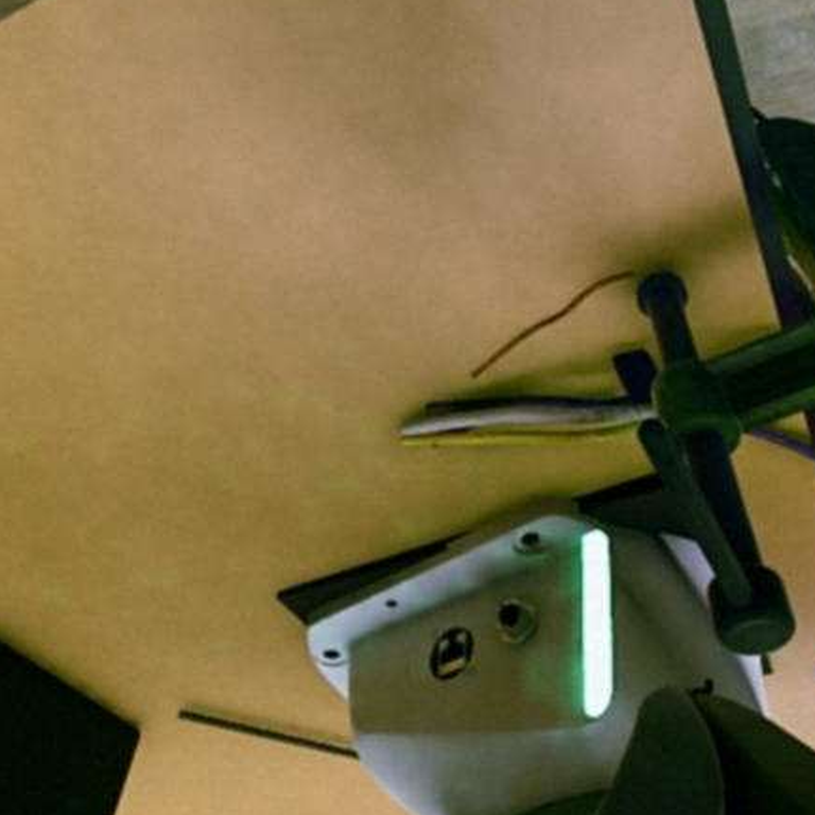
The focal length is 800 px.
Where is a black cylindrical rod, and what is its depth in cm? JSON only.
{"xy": [738, 581], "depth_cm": 16.7}
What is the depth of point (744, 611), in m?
0.171
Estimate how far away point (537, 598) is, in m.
0.342
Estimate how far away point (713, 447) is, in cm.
21.1
